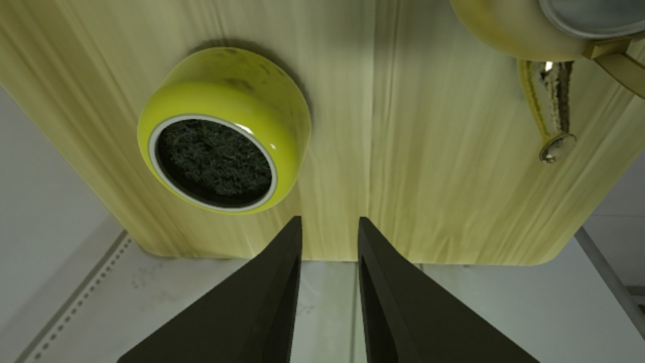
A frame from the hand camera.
How far must the fingertips go to be at the spot at pixel (613, 30)?
a. 2.9 inches b. 6.0 inches c. 25.4 inches d. 12.4 inches
Answer: b. 6.0 inches
Determine whether the spot at pixel (252, 172) is positioned to the right of the gripper in the frame.
a. Yes b. No
Answer: b. No
In the direction the gripper is pointing, how far off is the spot at pixel (252, 172)?
a. 0.6 inches b. 4.6 inches c. 1.2 inches d. 2.3 inches
Answer: b. 4.6 inches
Compute the distance from the fingertips to the spot at pixel (275, 116).
a. 8.3 inches b. 15.6 inches c. 2.3 inches d. 4.4 inches
Answer: d. 4.4 inches
